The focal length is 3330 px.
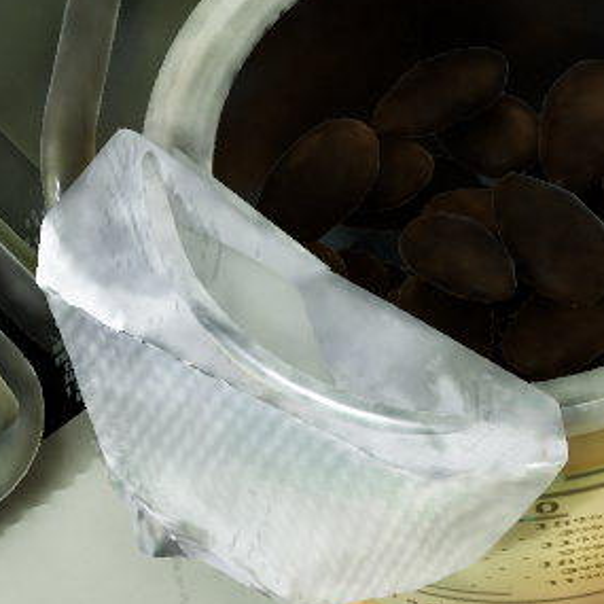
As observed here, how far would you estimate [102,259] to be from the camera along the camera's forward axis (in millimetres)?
397

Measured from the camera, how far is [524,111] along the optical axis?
17.26 inches

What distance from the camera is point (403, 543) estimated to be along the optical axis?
0.384 metres

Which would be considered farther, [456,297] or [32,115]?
[32,115]

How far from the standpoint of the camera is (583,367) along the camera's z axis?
0.426 meters

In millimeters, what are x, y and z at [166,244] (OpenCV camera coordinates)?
(-16, -7, 390)

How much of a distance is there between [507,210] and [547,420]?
0.059 meters

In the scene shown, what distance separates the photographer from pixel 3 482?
44.5cm

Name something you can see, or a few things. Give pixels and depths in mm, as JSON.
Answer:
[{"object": "almond", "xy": [321, 174], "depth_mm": 427}, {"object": "open can", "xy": [460, 488], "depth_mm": 368}]

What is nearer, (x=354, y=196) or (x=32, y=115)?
(x=354, y=196)

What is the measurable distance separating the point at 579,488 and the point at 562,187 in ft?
0.195

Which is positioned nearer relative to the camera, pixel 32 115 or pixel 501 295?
pixel 501 295

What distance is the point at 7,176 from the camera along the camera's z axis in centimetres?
50.5

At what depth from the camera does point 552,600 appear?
0.405 meters

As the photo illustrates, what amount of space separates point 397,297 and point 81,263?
5.2 cm

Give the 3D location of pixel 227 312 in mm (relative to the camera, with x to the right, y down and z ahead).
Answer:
(-9, 1, 387)

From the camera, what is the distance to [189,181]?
0.396 meters

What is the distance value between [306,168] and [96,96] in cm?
3.4
